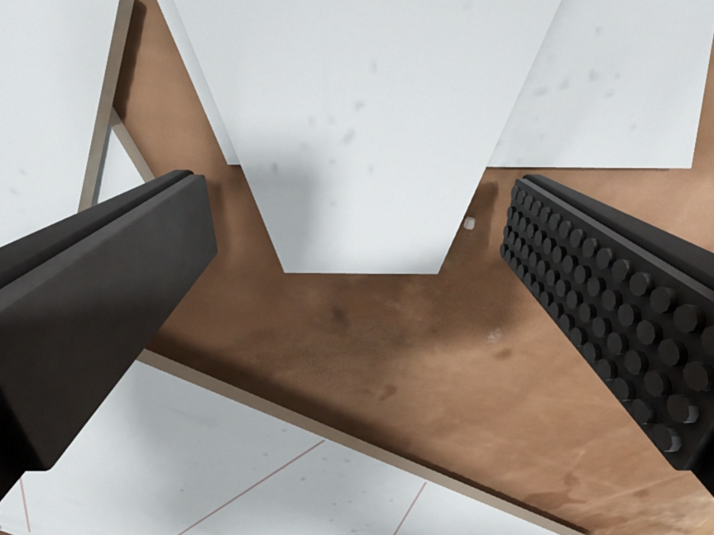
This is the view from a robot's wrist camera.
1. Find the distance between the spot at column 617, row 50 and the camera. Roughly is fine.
I'd estimate 0.09 m.
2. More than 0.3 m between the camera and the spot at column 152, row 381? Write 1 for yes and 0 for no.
0
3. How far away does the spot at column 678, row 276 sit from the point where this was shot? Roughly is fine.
Its depth is about 0.05 m.
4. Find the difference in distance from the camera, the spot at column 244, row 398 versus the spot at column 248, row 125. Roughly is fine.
0.04 m.
